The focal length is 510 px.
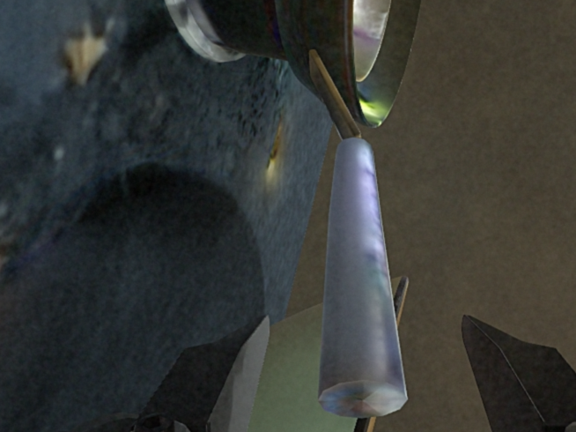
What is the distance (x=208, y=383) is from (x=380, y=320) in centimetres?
6.6

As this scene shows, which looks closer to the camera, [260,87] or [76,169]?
[76,169]

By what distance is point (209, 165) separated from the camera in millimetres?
407

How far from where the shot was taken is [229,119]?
42.1cm

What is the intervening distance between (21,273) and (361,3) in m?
0.270

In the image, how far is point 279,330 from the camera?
27.0cm

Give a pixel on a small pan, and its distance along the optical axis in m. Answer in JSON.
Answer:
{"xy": [354, 242], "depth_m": 0.169}

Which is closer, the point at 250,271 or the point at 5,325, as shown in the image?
the point at 5,325

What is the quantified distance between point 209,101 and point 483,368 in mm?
311

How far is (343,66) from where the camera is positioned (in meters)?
0.267

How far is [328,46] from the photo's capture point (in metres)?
0.263

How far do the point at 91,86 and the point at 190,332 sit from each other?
237 mm

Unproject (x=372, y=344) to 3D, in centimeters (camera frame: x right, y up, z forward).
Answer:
(2.4, -3.6, 14.3)

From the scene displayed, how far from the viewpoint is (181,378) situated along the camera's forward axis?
99 millimetres

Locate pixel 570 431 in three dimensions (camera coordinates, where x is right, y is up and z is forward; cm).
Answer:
(4.3, -3.3, 7.4)

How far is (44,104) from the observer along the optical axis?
0.819 feet

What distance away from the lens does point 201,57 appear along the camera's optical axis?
0.361m
